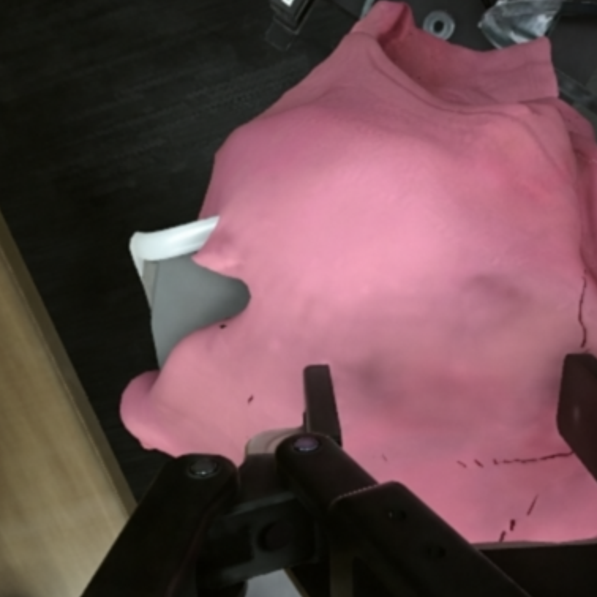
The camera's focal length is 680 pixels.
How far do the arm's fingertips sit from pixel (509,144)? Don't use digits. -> Three inches.
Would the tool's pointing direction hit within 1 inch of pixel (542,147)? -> No.
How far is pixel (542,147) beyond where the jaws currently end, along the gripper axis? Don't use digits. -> One inch.
